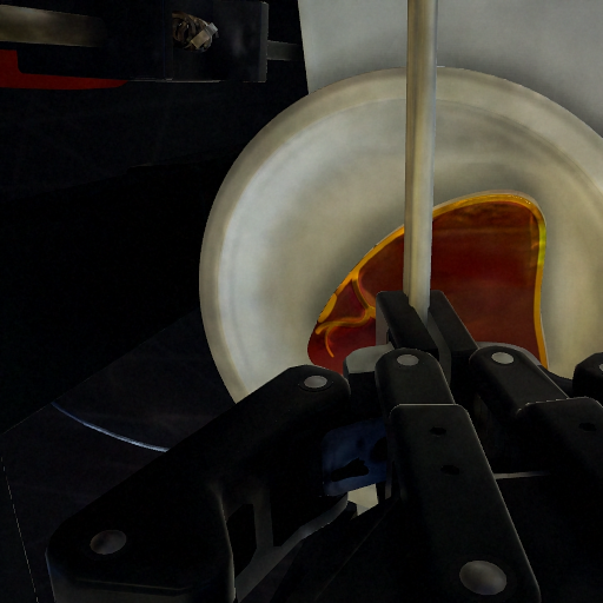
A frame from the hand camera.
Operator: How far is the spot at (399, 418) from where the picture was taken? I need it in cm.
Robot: 9.8 cm
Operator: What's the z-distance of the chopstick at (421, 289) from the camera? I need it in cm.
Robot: 15.1 cm
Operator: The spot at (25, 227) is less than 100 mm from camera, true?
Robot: no
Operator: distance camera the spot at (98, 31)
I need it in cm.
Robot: 12.2 cm
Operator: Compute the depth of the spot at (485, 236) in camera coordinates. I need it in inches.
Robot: 7.7 in
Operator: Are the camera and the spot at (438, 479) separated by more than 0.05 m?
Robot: yes
